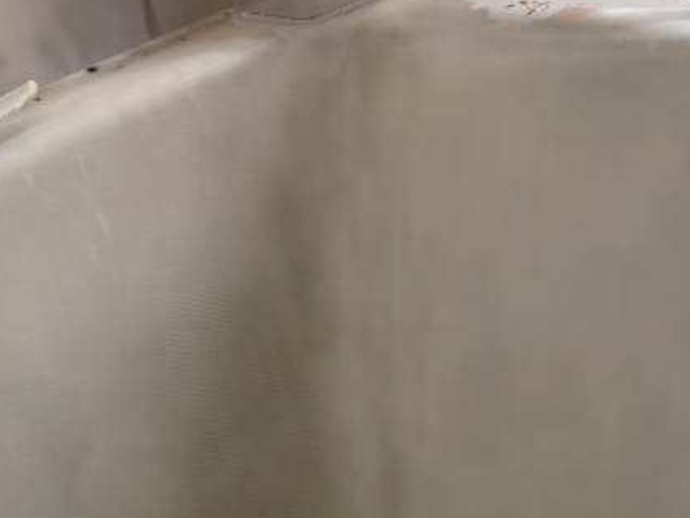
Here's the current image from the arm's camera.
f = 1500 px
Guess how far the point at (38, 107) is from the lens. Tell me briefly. It's 53.9 centimetres away.
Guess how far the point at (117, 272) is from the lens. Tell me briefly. It's 53.5 centimetres away.
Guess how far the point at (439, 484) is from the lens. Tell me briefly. It's 64.3 centimetres away.
